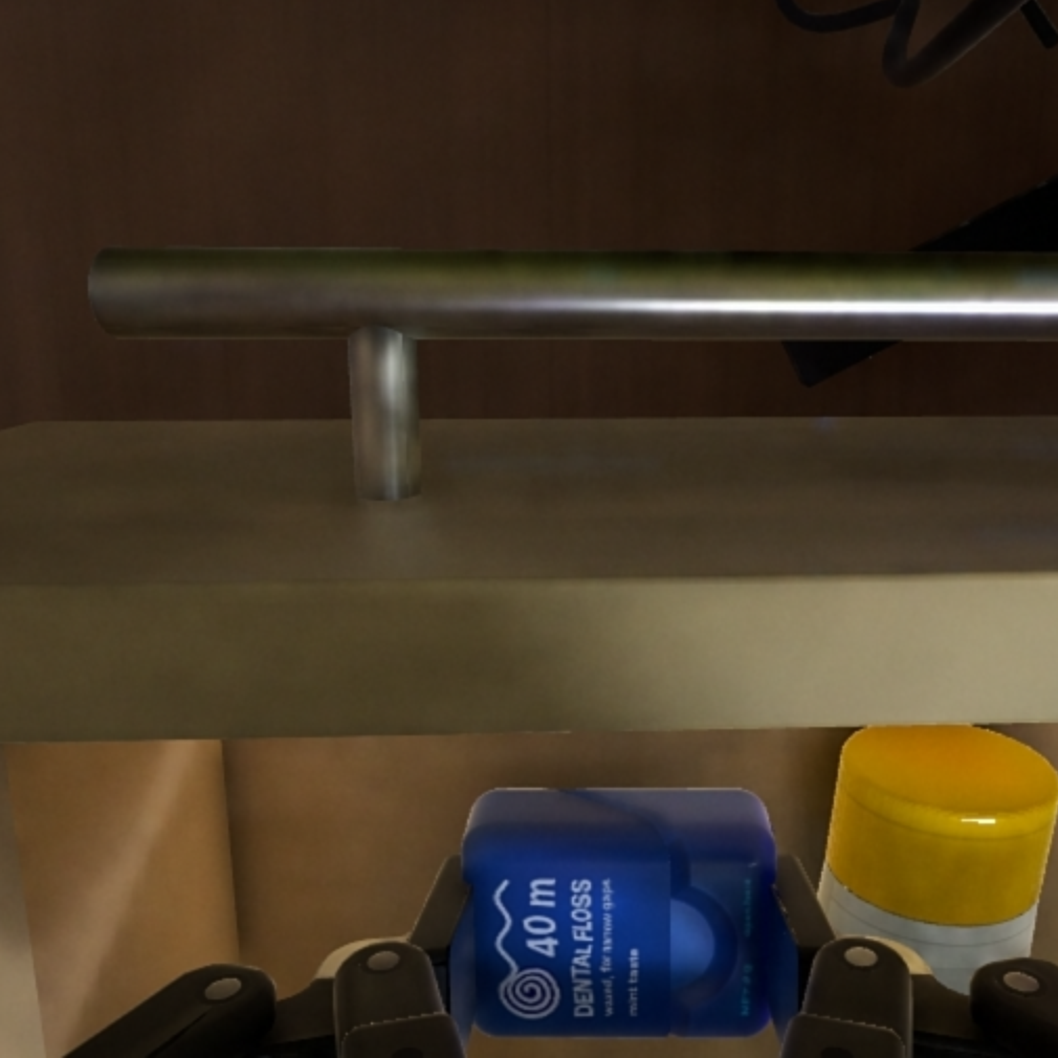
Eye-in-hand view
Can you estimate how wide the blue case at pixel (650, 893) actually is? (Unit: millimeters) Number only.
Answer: 47
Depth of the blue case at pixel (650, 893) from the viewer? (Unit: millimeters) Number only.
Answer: 145
